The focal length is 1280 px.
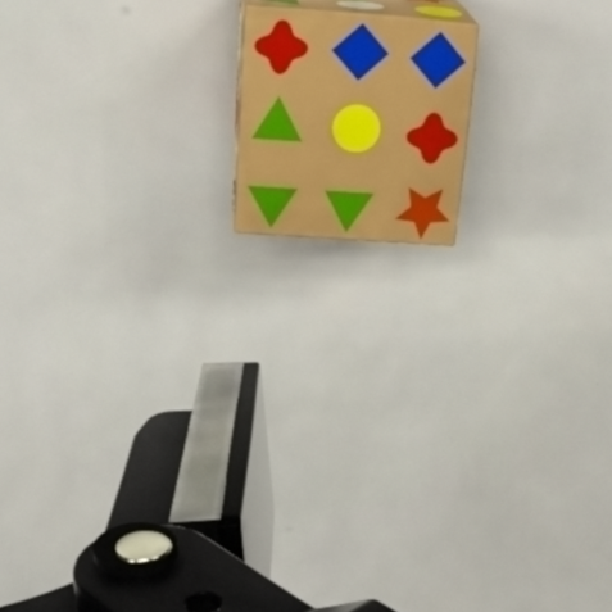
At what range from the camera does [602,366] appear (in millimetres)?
381

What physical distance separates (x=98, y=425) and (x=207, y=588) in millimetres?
281

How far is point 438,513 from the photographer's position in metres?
0.396

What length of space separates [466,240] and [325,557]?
0.111 m

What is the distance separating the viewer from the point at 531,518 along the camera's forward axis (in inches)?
15.68

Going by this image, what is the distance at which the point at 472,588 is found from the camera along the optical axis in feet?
1.333

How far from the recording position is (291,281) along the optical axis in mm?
367

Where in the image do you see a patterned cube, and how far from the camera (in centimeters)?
[354,62], 29.2 centimeters

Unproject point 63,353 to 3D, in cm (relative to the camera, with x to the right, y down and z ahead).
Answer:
(-6.9, 1.4, 37.2)

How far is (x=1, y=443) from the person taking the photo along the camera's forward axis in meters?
0.381

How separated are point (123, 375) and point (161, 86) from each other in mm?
85

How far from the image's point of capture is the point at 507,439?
1.273 ft

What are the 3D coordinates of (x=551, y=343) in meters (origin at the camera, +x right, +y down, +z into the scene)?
(0.073, 0.011, 0.378)

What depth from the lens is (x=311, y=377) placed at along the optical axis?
378 mm
